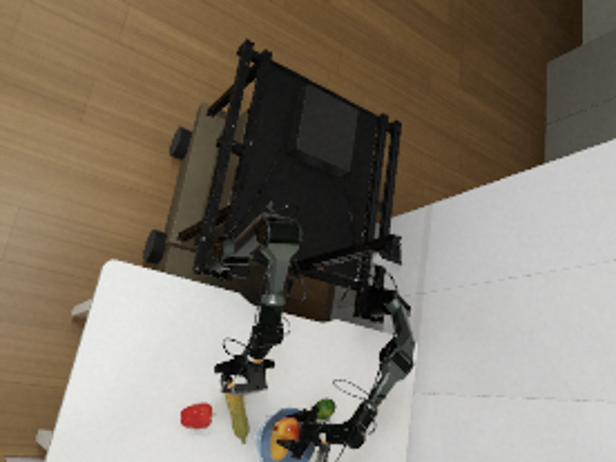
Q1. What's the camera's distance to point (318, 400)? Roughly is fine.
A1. 6 ft

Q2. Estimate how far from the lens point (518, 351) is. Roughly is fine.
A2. 5 ft

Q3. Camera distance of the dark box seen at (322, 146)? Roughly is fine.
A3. 6 ft

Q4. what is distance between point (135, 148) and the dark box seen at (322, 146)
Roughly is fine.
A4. 3 ft

